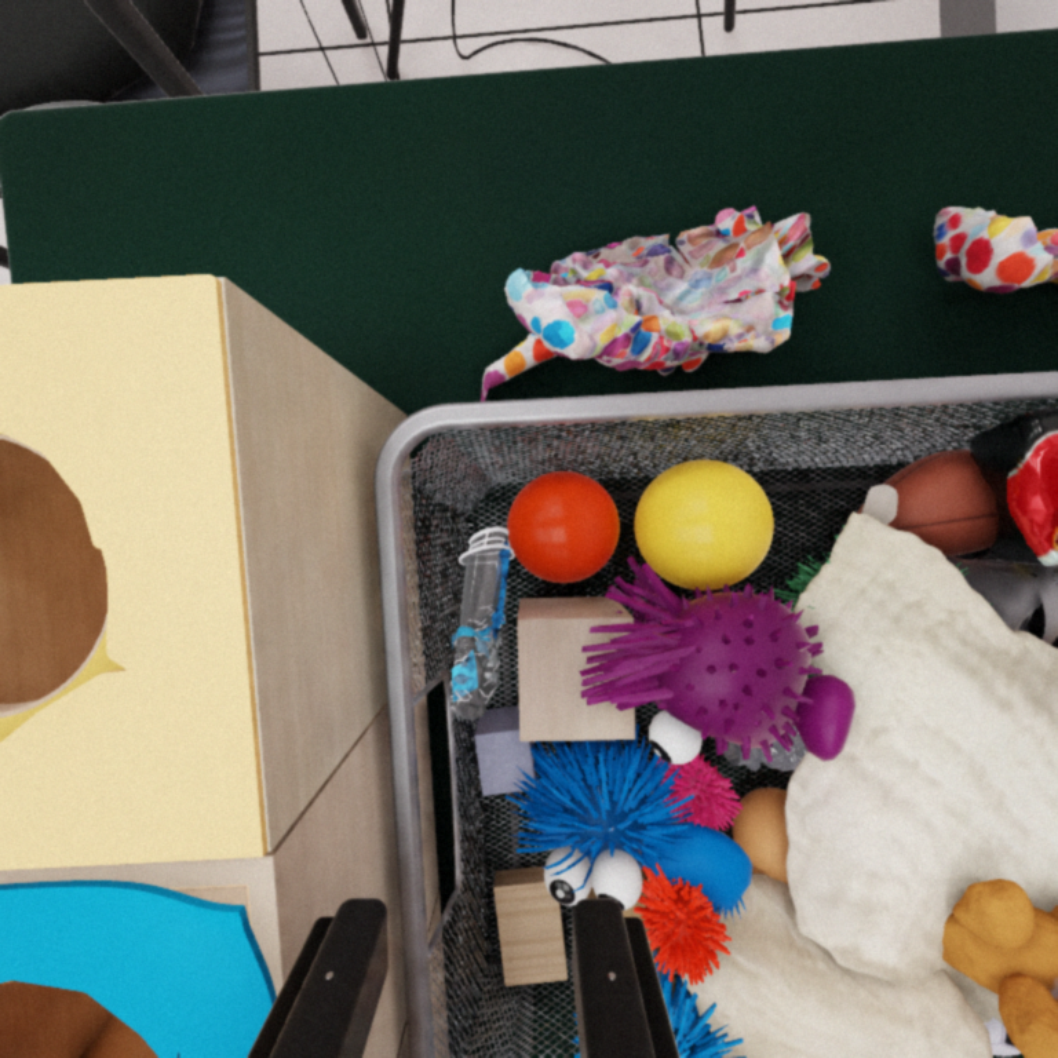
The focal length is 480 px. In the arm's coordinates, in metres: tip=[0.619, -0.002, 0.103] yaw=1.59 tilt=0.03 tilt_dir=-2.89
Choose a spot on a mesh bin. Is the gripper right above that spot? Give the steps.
Mesh bin: pixel (389, 593)
Spot straight below the gripper: (512, 675)
Gap right in the image ≈ -0.042 m
Gap up in the image ≈ 0.058 m
Image right, in the arm's axes = (cos(yaw), sin(yaw)) = (cos(1.59), sin(1.59)) = (-0.019, 1.000)
Image up, in the arm's axes = (-sin(yaw), cos(yaw)) = (-1.000, -0.019)
Move = gap right × image right + gap up × image up = -0.042 × (-0.019, 1.000) + 0.058 × (-1.000, -0.019) = (-0.057, -0.043) m
Goal = tip + move = (0.619, -0.002) + (-0.057, -0.043) = (0.562, -0.045) m
Distance to move = √((-0.057)² + (-0.043)²) = 0.071 m
Lined up (within 0.02 m)? 0.071 ≥ 0.02, so no
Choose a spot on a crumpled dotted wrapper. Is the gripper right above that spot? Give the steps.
Crumpled dotted wrapper: pixel (752, 288)
Spot straight below the gripper: (512, 675)
Gap right in the image ≈ 0.102 m
Gap up in the image ≈ 0.181 m
Image right, in the arm's axes = (cos(yaw), sin(yaw)) = (cos(1.59), sin(1.59)) = (-0.019, 1.000)
Image up, in the arm's axes = (-sin(yaw), cos(yaw)) = (-1.000, -0.019)
Move = gap right × image right + gap up × image up = 0.102 × (-0.019, 1.000) + 0.181 × (-1.000, -0.019) = (-0.183, 0.099) m
Goal = tip + move = (0.619, -0.002) + (-0.183, 0.099) = (0.436, 0.097) m
Distance to move = √((-0.183)² + 0.099²) = 0.208 m
Lined up (within 0.02 m)? 0.208 ≥ 0.02, so no
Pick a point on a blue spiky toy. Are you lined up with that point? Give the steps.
Blue spiky toy: pixel (591, 788)
Spot straight below the gripper: (512, 675)
Gap right in the image ≈ 0.036 m
Gap up in the image ≈ -0.031 m
Image right, in the arm's axes = (cos(yaw), sin(yaw)) = (cos(1.59), sin(1.59)) = (-0.019, 1.000)
Image up, in the arm's axes = (-sin(yaw), cos(yaw)) = (-1.000, -0.019)
Move = gap right × image right + gap up × image up = 0.036 × (-0.019, 1.000) + (-0.031) × (-1.000, -0.019) = (0.030, 0.037) m
Goal = tip + move = (0.619, -0.002) + (0.030, 0.037) = (0.649, 0.035) m
Distance to move = √(0.030² + 0.037²) = 0.048 m
Lined up (within 0.02 m)? 0.048 ≥ 0.02, so no
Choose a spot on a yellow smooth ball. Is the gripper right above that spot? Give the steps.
Yellow smooth ball: pixel (712, 518)
Spot straight below the gripper: (512, 675)
Gap right in the image ≈ 0.083 m
Gap up in the image ≈ 0.085 m
Image right, in the arm's axes = (cos(yaw), sin(yaw)) = (cos(1.59), sin(1.59)) = (-0.019, 1.000)
Image up, in the arm's axes = (-sin(yaw), cos(yaw)) = (-1.000, -0.019)
Move = gap right × image right + gap up × image up = 0.083 × (-0.019, 1.000) + 0.085 × (-1.000, -0.019) = (-0.087, 0.081) m
Goal = tip + move = (0.619, -0.002) + (-0.087, 0.081) = (0.532, 0.079) m
Distance to move = √((-0.087)² + 0.081²) = 0.119 m
Lined up (within 0.02 m)? 0.119 ≥ 0.02, so no
